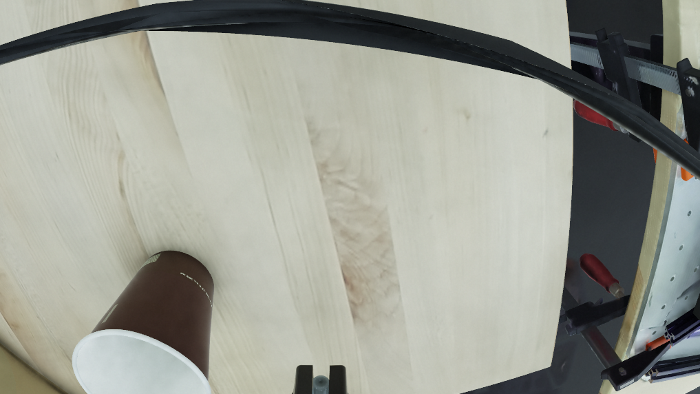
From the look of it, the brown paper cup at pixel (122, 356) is 27 cm from the camera.
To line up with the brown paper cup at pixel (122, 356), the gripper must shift left.
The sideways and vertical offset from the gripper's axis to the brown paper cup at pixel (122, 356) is 14 cm left and 4 cm down.
